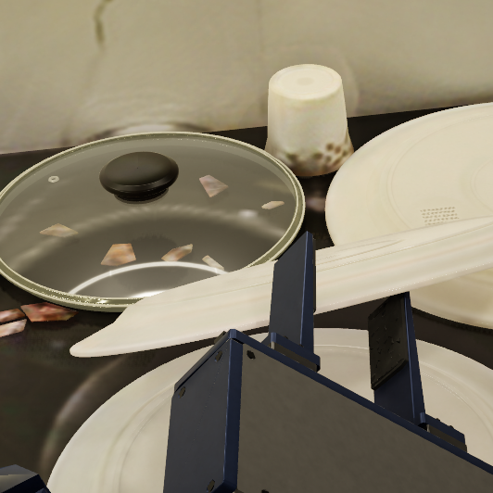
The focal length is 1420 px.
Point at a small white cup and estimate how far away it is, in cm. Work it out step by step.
Location: (309, 151)
Edges: (294, 65), (313, 175)
Span in the image = √((313 - 294)² + (175 - 65)²) = 112 px
Real span ≈ 8.8 cm
Depth = focal length · real span / span in the image = 1420 · 8.8 / 112 = 111.6 cm
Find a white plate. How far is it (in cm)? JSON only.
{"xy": [334, 271], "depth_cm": 71.1}
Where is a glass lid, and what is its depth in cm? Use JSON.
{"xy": [89, 208], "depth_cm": 102.1}
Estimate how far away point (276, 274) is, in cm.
67.8
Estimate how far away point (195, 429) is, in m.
0.559
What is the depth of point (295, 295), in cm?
64.6
